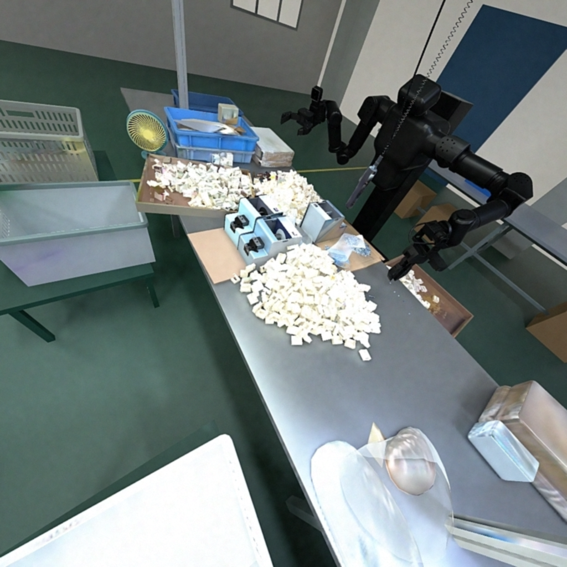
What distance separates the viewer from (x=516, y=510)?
609 millimetres

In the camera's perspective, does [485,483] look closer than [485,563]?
No

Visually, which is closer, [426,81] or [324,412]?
[324,412]

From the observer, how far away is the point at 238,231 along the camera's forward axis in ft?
2.84

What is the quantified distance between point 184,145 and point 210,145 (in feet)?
0.43

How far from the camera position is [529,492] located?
64.6 cm

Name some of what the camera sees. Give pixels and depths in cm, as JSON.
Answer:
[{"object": "small desk fan", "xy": [153, 135], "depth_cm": 105.6}]

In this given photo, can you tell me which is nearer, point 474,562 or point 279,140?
point 474,562

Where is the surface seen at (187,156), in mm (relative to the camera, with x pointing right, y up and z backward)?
(-510, 674, -1186)

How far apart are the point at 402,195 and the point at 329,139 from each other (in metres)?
0.60

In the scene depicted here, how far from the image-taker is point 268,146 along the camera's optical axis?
138.8 centimetres

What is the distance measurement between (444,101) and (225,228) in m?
1.22

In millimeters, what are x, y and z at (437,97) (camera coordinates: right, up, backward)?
(644, 778, -936)

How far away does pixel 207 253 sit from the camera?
2.816 feet

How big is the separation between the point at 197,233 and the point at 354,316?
2.251 ft

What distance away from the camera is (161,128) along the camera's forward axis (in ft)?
3.46

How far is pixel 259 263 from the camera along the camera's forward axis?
0.84 m

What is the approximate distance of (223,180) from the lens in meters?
1.14
